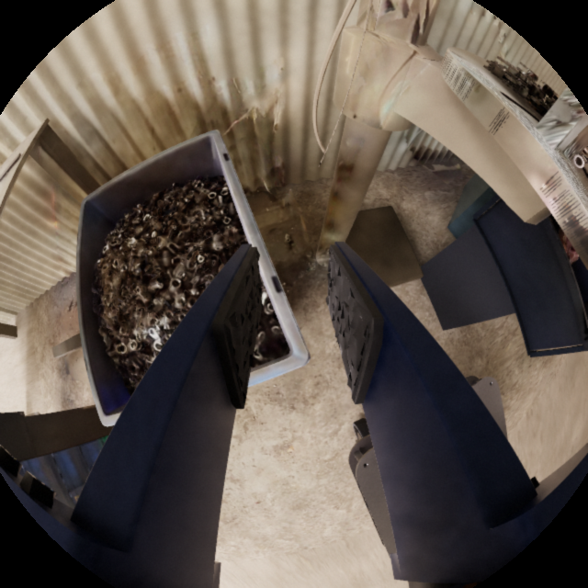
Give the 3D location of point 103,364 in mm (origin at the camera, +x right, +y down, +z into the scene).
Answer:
(-283, 104, 261)

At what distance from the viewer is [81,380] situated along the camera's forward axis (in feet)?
2.675

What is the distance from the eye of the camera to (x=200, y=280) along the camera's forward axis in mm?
312

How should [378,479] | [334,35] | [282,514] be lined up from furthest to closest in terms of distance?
[282,514], [378,479], [334,35]

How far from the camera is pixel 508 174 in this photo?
0.184 meters

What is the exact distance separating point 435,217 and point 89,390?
199.1cm

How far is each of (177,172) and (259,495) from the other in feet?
3.690

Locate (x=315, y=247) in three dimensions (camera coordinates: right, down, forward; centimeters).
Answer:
(9.2, -19.7, 98.9)

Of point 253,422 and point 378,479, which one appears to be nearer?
point 378,479

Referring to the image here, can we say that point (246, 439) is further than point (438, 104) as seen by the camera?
Yes

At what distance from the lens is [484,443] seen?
16mm

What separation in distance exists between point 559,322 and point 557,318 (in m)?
0.010

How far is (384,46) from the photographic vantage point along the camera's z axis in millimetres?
156

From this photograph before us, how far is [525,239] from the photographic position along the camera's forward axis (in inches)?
13.33

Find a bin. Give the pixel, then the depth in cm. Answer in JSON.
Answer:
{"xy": [112, 401], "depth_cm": 24.6}

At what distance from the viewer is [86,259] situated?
290 millimetres

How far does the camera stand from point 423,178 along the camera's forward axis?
43.84 inches

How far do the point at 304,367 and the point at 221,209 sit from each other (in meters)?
0.672
